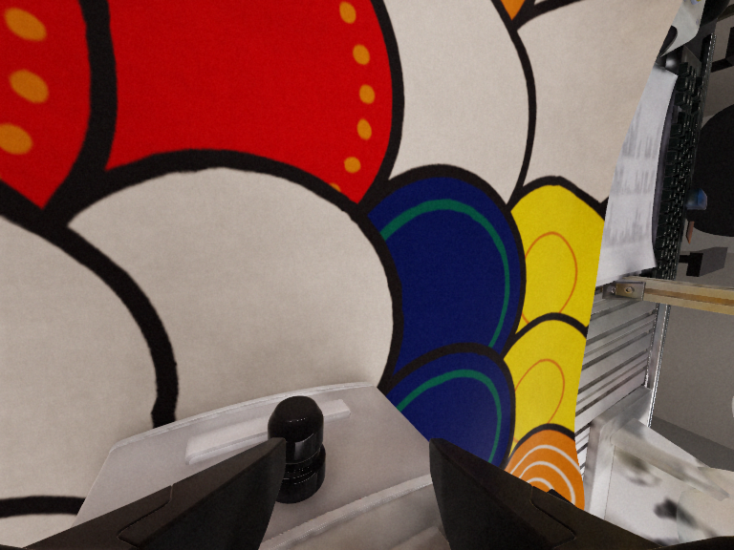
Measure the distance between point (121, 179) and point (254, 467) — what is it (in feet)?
0.51

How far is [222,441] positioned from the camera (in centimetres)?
14.0

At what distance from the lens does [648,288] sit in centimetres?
39.5

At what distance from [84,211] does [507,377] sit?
1.282 ft

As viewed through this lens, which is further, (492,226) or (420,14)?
(492,226)

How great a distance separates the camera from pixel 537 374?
1.153 ft

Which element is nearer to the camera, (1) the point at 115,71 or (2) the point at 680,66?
(1) the point at 115,71

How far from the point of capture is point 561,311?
0.35 metres

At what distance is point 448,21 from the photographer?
8.40 inches

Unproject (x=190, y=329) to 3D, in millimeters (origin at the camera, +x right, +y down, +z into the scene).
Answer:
(-105, 33, 159)

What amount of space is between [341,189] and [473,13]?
0.636 ft

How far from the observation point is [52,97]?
0.12m

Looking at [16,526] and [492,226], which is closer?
[16,526]

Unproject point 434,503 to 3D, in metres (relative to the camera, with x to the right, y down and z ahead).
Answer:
(0.030, 0.102, 0.119)

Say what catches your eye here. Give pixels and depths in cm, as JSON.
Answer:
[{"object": "black keyboard", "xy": [675, 194], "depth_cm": 43.0}]

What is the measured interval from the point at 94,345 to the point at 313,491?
135mm

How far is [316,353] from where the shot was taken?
20.0cm

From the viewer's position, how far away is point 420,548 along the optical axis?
95 mm
